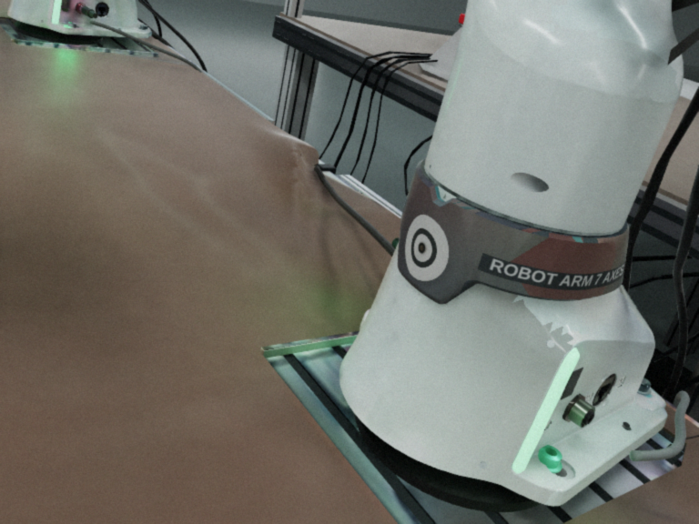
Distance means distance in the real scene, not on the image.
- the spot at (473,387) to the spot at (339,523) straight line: 10 cm
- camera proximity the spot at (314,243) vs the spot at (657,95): the spot at (657,95)
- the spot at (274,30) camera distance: 211 cm
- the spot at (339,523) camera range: 35 cm
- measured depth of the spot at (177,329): 48 cm
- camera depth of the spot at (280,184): 76 cm
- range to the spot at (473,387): 37 cm
